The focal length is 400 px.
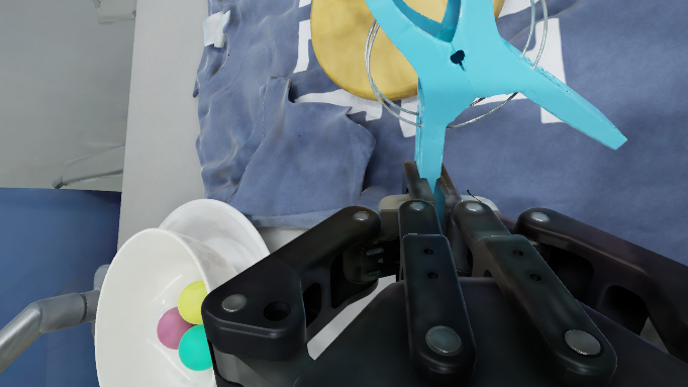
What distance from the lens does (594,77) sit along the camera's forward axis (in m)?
0.230

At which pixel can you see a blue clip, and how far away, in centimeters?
[449, 77], 12.5 centimeters

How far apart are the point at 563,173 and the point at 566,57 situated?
0.229 feet

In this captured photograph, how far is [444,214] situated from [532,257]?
0.043 m

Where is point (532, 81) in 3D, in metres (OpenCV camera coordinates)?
(0.059, -0.035, 0.125)

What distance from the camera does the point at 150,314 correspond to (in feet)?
1.350

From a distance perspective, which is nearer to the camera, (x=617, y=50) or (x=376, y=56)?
(x=617, y=50)

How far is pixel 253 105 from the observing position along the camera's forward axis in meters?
0.395

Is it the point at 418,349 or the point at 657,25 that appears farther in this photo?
the point at 657,25

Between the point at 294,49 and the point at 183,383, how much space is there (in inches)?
13.10

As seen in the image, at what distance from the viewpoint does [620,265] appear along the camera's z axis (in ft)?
0.338

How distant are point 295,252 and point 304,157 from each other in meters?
0.225

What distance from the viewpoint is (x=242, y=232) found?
0.367 meters

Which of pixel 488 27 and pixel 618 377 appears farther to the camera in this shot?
pixel 488 27

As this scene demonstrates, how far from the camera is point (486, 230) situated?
0.375ft

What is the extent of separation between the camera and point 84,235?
0.840 m

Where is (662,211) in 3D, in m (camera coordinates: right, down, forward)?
(0.165, 0.009, 0.208)

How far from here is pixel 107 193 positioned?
858mm
